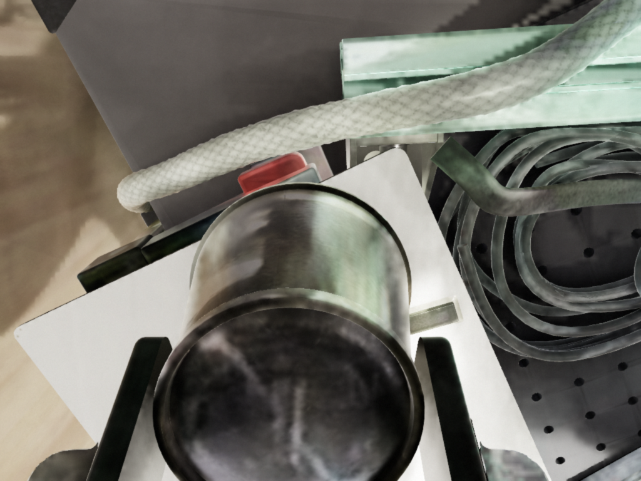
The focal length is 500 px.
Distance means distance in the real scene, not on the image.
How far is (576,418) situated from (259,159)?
0.796 ft

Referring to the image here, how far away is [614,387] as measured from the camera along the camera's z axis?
0.958 feet

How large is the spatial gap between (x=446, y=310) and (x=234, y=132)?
120 millimetres

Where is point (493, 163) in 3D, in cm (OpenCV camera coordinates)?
(8.0, -3.6, 23.1)

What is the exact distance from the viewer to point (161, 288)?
225mm

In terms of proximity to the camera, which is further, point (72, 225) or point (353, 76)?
point (72, 225)

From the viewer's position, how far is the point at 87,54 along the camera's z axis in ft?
0.803

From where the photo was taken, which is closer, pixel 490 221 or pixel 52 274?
pixel 490 221

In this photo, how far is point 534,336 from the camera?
28.1 cm

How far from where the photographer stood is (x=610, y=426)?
0.301 meters

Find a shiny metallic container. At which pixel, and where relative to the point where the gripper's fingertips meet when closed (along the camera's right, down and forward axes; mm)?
(302, 291), offset (3, -16, -29)

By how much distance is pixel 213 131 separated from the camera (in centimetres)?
25.6

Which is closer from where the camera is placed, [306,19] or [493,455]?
[493,455]

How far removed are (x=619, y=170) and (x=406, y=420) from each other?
190 mm

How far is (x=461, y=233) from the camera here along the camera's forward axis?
24.2 centimetres

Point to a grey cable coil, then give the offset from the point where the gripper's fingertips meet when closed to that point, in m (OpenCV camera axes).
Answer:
(590, 297), offset (0.144, 0.003, 0.130)

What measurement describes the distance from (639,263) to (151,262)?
22.0cm

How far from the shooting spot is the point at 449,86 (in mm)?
185

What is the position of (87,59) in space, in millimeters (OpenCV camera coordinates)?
(-114, -89, 245)
